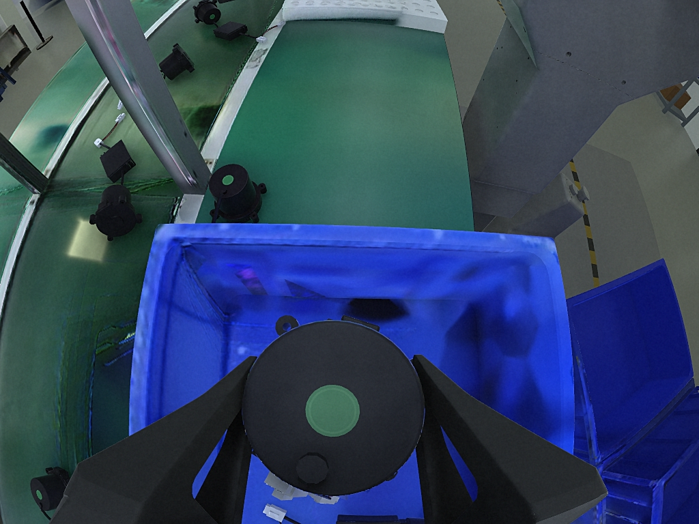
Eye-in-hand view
need distance the spot at [239, 447] to the black cylindrical component at pixel [352, 432]
Use centimeters. No need to be exact. Leave out the unit.

4

need distance the spot at [151, 308] to the spot at [527, 231]
Use centimeters. No need to be exact. Leave out the unit.

88

need distance the spot at [518, 322] to the spot at [403, 462]
Use centimeters. No need to be exact. Leave out the unit.

26

need distance the spot at [209, 297] to the spot at [431, 355]
Use centimeters. No need to be exact. Leave out the unit.

27

Looking at this photo, what's the depth of the spot at [151, 308]? Use centimeters. No need to be exact. Leave out the unit.

21

